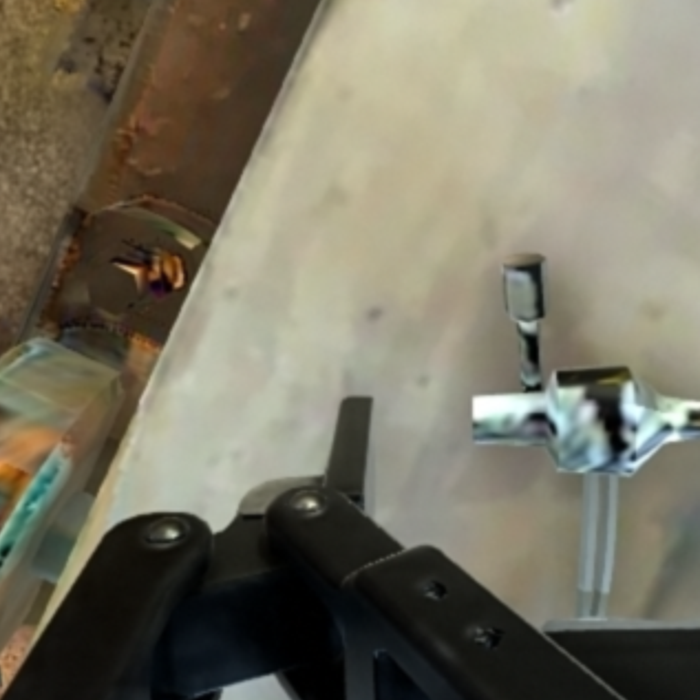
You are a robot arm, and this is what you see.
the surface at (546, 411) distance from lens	7.0 inches
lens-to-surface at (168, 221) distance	11.3 inches
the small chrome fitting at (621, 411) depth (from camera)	6.7 inches
